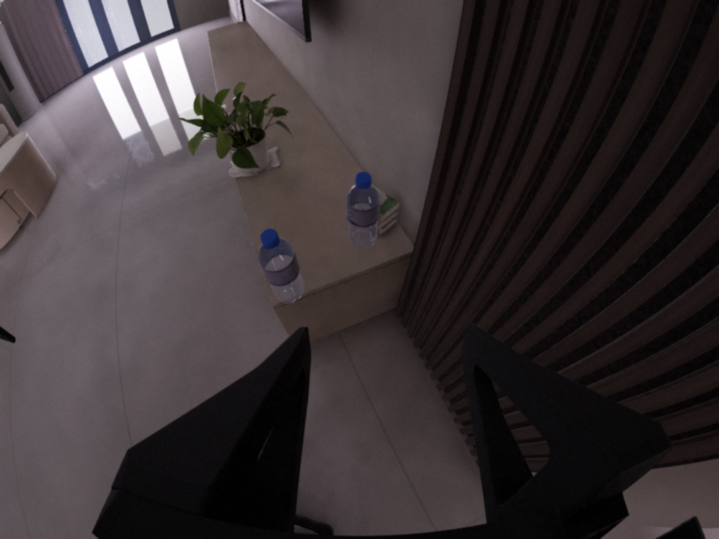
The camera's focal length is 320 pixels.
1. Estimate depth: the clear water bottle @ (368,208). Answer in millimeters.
592 millimeters.
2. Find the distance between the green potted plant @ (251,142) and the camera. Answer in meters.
0.819 meters.
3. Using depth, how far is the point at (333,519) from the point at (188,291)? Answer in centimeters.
83.4 centimeters.
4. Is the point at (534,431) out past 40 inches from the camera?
Nope.
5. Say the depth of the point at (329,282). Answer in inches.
26.4 inches.
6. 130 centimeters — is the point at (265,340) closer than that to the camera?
Yep.
